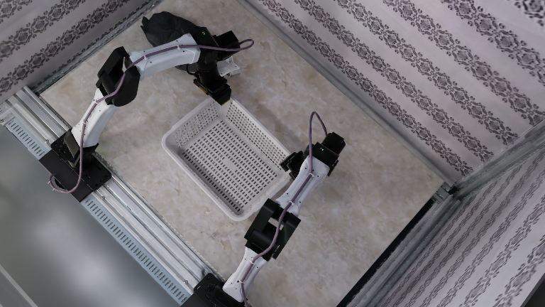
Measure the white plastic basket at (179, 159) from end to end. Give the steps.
True size ≈ 35.5 cm
Edge pixels: (188, 113), (272, 197)
Apparent size = √((272 − 188)² + (197 − 113)²) = 119 px
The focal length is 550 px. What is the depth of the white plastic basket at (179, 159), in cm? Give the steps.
Depth = focal length × true size / apparent size = 550 × 35.5 / 119 = 164.1 cm
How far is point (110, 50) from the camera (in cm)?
180.7
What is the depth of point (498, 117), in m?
1.433
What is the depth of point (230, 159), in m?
1.716
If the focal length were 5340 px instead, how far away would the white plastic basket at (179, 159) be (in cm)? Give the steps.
Depth = focal length × true size / apparent size = 5340 × 35.5 / 119 = 1593.0 cm
